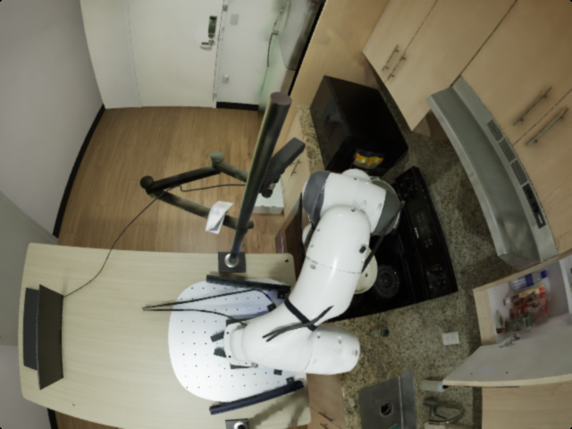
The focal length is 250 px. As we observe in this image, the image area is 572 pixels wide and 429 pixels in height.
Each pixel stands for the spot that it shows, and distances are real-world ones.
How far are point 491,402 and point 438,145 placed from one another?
4.289 ft

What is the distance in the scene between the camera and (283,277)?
2.990 feet

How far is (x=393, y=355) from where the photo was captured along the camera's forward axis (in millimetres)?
1112

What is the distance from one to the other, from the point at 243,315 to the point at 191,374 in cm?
28.5

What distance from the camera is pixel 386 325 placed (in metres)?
1.18

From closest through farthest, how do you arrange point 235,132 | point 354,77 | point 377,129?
point 377,129, point 354,77, point 235,132

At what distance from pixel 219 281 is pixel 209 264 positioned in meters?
0.09

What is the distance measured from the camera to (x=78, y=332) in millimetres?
595

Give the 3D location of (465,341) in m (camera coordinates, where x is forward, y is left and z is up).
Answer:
(0.916, -0.932, -0.662)

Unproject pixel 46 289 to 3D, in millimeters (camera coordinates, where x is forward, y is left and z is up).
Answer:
(486, 761, -237)

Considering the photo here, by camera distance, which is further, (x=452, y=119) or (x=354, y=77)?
(x=354, y=77)

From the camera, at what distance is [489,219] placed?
54.4cm

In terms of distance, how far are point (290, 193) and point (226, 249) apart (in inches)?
28.04

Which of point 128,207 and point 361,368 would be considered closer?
point 361,368

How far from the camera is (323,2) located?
111.2 centimetres

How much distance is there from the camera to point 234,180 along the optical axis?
7.648 ft

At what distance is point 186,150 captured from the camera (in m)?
2.35
